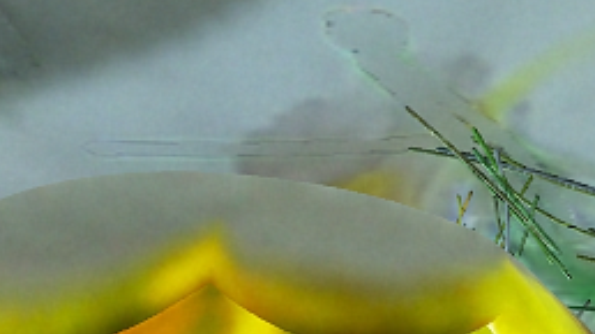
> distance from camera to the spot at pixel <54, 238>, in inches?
I'd say 3.2 inches.
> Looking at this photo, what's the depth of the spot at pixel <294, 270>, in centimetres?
Close to 7.6 centimetres.
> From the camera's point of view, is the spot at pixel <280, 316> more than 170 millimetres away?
No
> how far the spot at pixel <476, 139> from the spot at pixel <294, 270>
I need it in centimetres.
The distance is about 8.0 centimetres.
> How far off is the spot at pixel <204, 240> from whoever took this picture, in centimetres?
I'd say 7.7 centimetres.
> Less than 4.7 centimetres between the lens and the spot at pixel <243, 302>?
No
